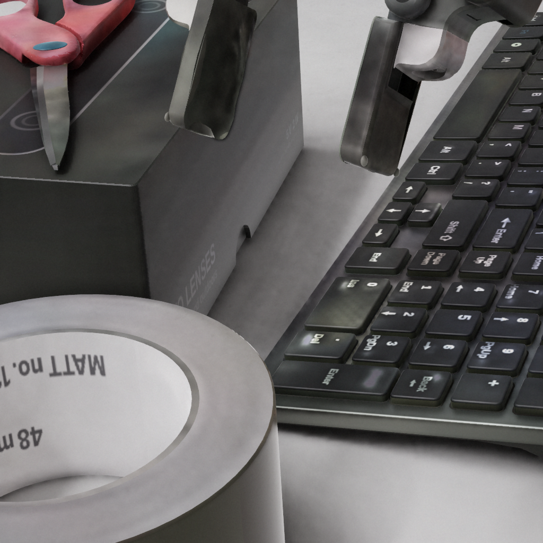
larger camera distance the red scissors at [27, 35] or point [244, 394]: The red scissors at [27, 35].
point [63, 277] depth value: 44.0 cm.
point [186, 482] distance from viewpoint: 33.5 cm.
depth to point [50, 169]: 43.0 cm.
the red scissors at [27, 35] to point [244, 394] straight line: 20.4 cm.
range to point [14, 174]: 42.9 cm.
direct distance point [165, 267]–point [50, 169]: 4.9 cm.
